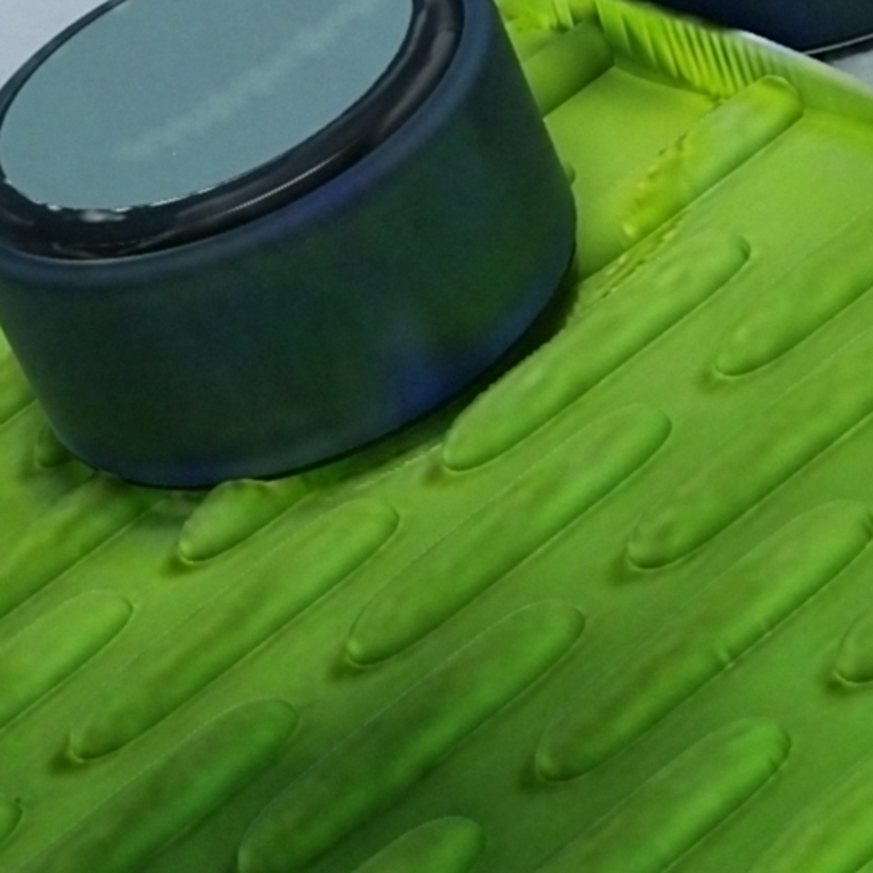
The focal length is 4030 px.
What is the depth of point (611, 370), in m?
0.424
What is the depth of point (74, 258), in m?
0.416
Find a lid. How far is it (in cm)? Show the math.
Position in the image: (359, 269)
Edges: (6, 339), (527, 79)
Size in pixels = sqrt((527 - 6)^2 + (339 - 79)^2) = 582 px
Actual size ≈ 6.2 cm
Depth = focal length * actual size / size in pixels = 4030 * 6.2 / 582 = 42.9 cm
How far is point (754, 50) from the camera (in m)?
0.451
